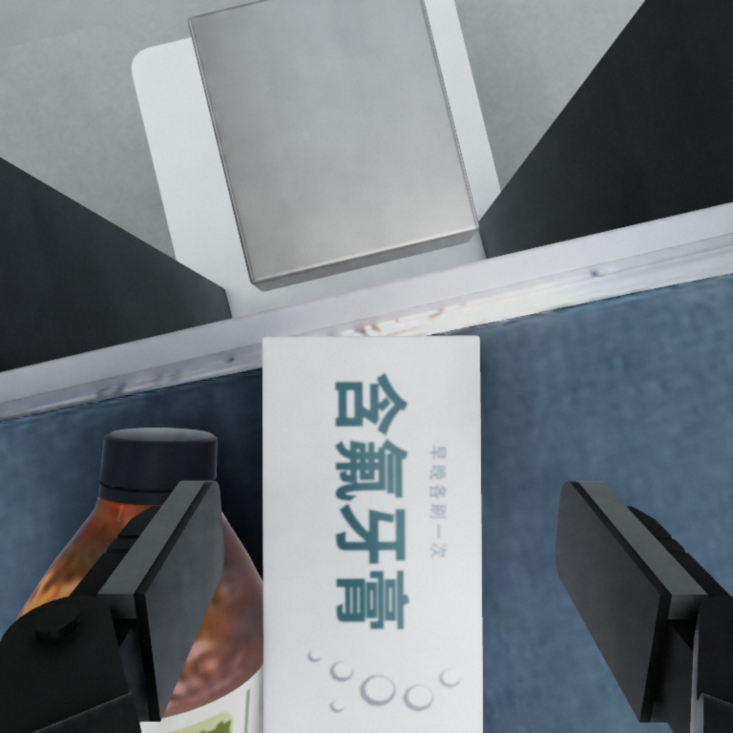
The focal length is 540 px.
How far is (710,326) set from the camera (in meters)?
0.186

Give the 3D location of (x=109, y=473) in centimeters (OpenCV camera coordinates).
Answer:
(-6.6, 2.8, 13.9)

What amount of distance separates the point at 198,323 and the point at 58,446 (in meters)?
0.402

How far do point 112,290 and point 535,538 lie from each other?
0.329 meters

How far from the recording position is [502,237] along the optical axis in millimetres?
652

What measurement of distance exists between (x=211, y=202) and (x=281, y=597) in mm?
697

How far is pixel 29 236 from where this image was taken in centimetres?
29.5

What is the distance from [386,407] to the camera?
0.466 ft

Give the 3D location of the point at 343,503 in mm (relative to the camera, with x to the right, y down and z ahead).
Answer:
(-6, 36, 142)

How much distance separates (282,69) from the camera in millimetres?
228

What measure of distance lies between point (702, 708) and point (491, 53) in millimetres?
1068

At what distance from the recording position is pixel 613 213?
1.273 feet

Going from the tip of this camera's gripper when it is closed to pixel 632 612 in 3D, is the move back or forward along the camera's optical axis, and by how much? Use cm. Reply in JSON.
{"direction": "back", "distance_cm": 3.2}

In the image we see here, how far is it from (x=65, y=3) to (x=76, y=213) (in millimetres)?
844

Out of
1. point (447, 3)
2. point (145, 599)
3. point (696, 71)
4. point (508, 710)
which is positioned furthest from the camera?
point (447, 3)

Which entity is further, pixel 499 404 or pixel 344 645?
pixel 499 404

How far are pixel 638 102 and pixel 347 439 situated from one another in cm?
30.8

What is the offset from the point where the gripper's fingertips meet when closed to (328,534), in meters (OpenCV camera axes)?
(-0.015, 0.012, 0.028)

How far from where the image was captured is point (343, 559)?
0.465 ft

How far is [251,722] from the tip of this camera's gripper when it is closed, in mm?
74

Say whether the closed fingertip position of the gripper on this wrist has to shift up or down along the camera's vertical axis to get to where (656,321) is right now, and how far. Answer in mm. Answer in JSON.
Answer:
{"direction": "up", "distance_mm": 48}

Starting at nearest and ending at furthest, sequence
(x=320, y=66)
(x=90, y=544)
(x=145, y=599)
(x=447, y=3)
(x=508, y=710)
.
(x=145, y=599) → (x=90, y=544) → (x=508, y=710) → (x=320, y=66) → (x=447, y=3)

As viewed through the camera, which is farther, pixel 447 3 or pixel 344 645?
pixel 447 3

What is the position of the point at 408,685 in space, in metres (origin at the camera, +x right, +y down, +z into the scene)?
(0.011, 0.084, 0.141)

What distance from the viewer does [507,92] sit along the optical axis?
932 millimetres

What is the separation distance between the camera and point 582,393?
186 millimetres

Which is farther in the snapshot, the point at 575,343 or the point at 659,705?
the point at 575,343
